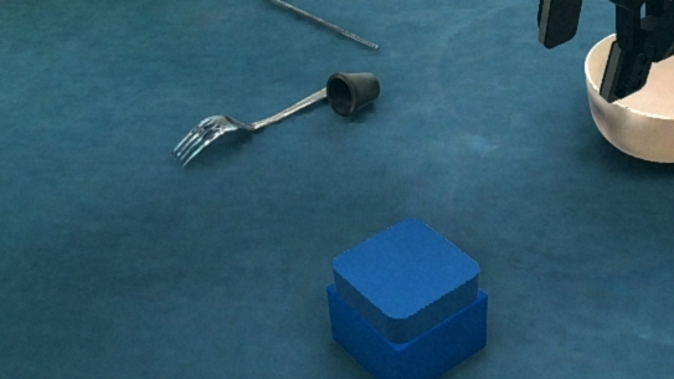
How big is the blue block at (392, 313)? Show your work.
Physical size ≈ 9.0 cm
Endpoints: (342, 346), (474, 260)
Size in the image = √((474 - 342)² + (346 - 260)²) = 158 px
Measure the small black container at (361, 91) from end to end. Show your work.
Physical size ≈ 3.9 cm
Endpoints: (326, 95), (379, 95)
Size in the image = 379 - 326 = 53 px
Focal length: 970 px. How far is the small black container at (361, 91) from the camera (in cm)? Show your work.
Distance = focal length × physical size / size in the image = 970 × 3.9 / 53 = 71.4 cm
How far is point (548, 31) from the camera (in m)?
0.515
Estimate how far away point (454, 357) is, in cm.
52.8
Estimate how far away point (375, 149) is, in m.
0.684
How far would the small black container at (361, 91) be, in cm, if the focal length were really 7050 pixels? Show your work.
Distance = focal length × physical size / size in the image = 7050 × 3.9 / 53 = 518.8 cm
